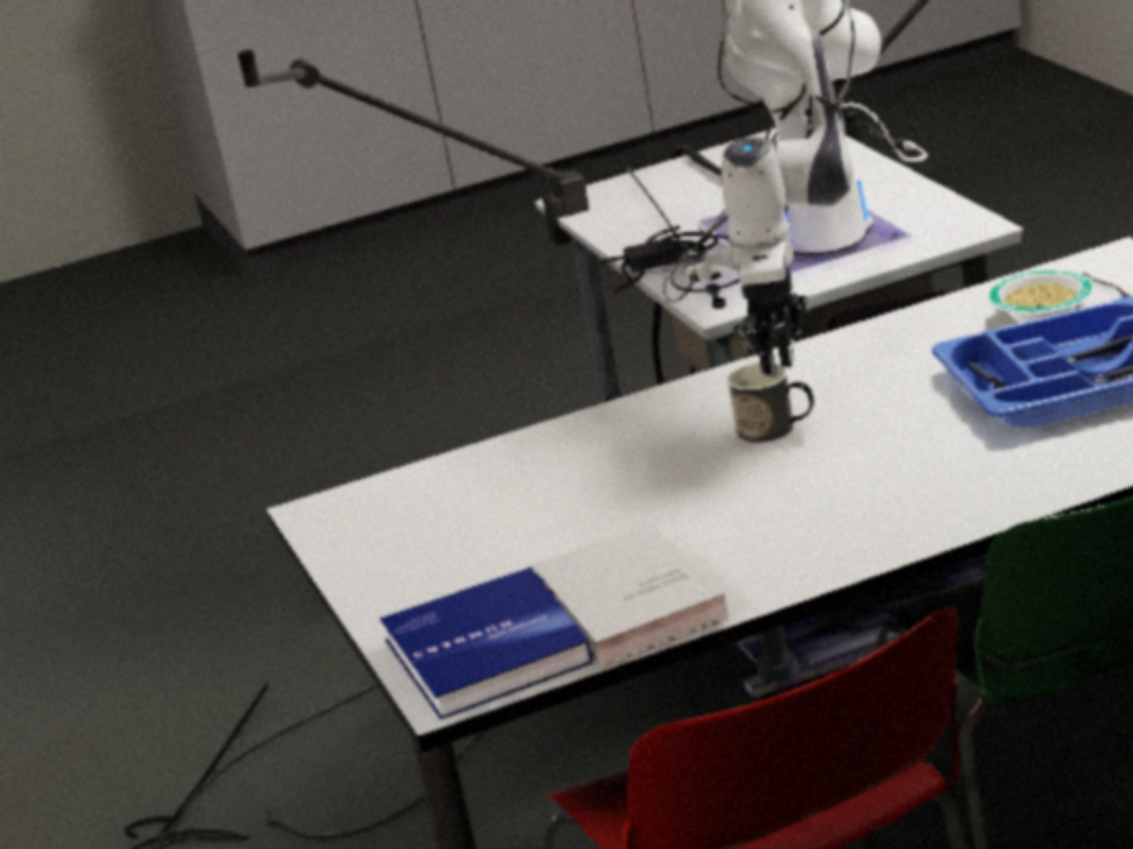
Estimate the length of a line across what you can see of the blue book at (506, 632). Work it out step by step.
Real size ~ 21.7 cm
Endpoints: (406, 670), (565, 611)
Size in the image = sqrt((565 - 406)**2 + (670 - 611)**2) = 170 px
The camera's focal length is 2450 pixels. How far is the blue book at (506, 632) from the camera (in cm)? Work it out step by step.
Depth = focal length * real size / size in the image = 2450 * 21.7 / 170 = 312.7 cm
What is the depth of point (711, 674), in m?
4.468
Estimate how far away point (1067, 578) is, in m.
3.290
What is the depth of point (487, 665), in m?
3.078
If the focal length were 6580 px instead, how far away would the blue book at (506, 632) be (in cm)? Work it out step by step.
Depth = focal length * real size / size in the image = 6580 * 21.7 / 170 = 839.9 cm
